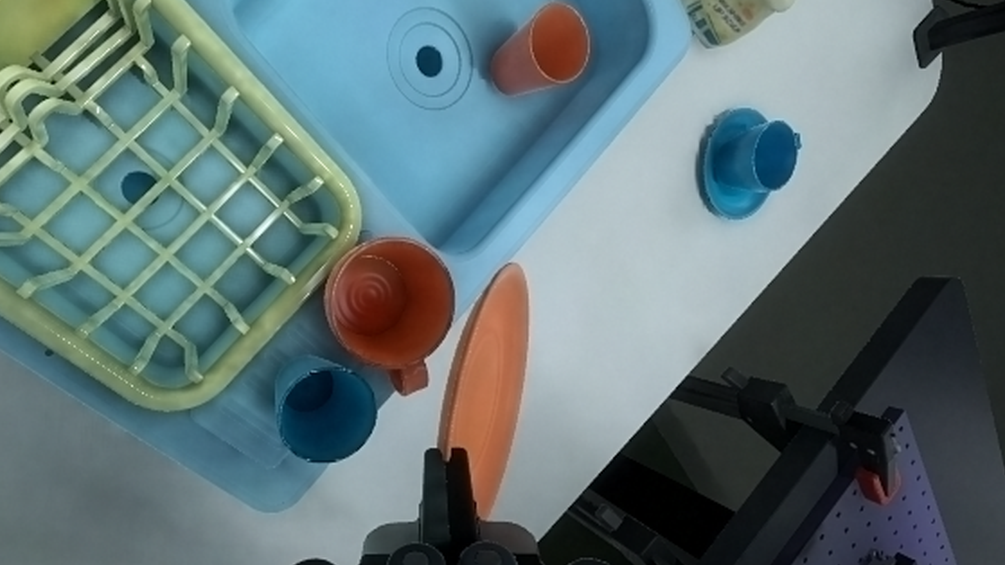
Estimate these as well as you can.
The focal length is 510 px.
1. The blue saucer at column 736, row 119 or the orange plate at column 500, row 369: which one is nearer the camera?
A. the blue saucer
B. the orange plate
B. the orange plate
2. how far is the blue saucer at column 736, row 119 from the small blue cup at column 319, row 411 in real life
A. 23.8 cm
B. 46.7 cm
B. 46.7 cm
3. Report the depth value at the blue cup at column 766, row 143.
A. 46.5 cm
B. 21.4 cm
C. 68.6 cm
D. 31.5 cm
A. 46.5 cm
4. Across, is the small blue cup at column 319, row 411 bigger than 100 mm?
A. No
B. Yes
A. No
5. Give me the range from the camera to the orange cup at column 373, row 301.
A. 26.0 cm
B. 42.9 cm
A. 26.0 cm
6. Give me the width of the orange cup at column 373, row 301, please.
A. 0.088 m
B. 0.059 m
B. 0.059 m
